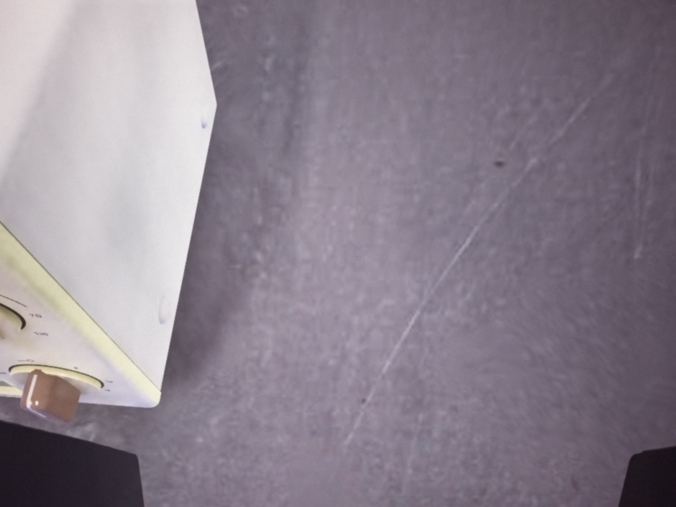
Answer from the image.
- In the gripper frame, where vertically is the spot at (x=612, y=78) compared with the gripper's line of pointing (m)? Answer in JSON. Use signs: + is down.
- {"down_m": -0.057}
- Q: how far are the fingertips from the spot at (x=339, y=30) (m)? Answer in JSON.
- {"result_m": 0.420}
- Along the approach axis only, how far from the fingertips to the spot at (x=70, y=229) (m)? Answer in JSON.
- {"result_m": 0.094}
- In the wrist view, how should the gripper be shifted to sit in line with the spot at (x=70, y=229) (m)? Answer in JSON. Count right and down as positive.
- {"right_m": -0.084, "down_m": -0.014}
